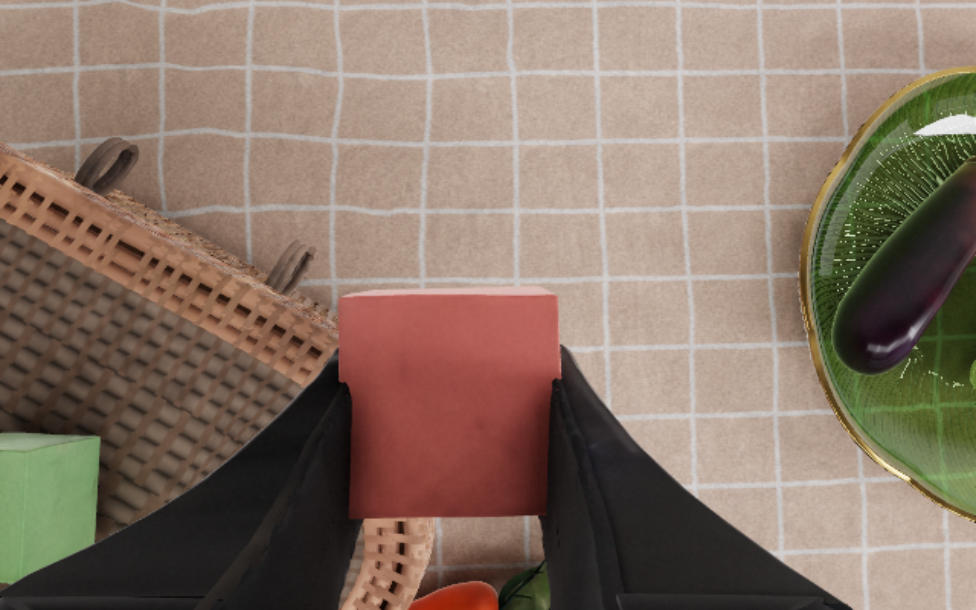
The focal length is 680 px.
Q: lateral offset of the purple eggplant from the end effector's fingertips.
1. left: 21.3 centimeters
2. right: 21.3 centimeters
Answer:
2. right: 21.3 centimeters
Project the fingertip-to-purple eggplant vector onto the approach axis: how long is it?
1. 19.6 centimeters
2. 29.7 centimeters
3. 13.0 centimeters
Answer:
1. 19.6 centimeters
